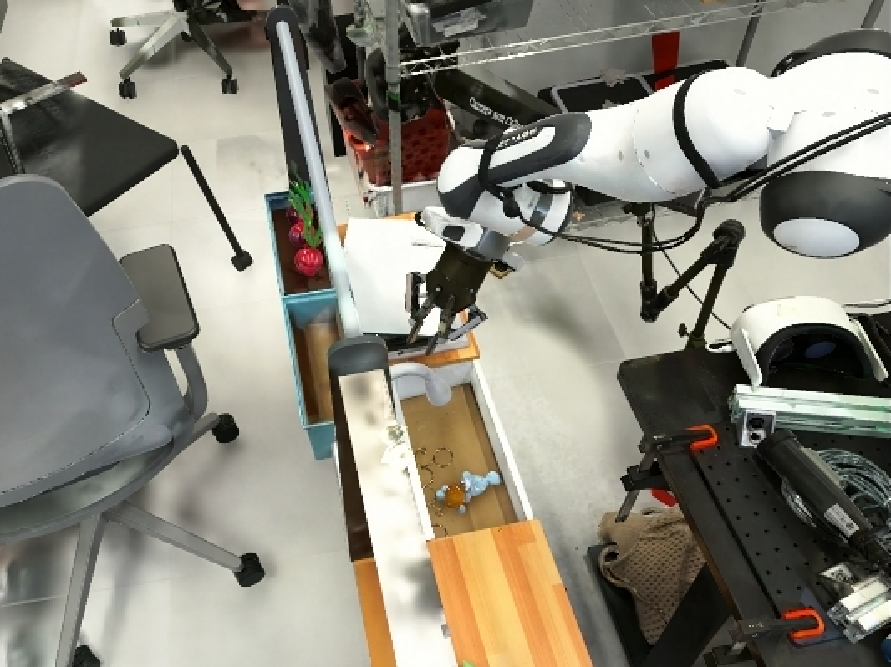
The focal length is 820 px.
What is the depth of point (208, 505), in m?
1.95
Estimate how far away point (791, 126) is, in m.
0.74
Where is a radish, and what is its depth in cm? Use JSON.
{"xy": [303, 263], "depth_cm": 140.1}
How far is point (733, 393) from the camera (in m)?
1.19
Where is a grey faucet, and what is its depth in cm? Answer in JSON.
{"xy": [442, 390], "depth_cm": 122.3}
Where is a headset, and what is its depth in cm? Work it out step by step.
Location: (803, 340)
Endpoints: (732, 342), (867, 337)
Apparent size = sqrt((867 - 732)^2 + (342 - 337)^2) = 135 px
Real size: about 18.1 cm
Distance = focal length * real size / apparent size = 820 * 18.1 / 135 = 109.9 cm
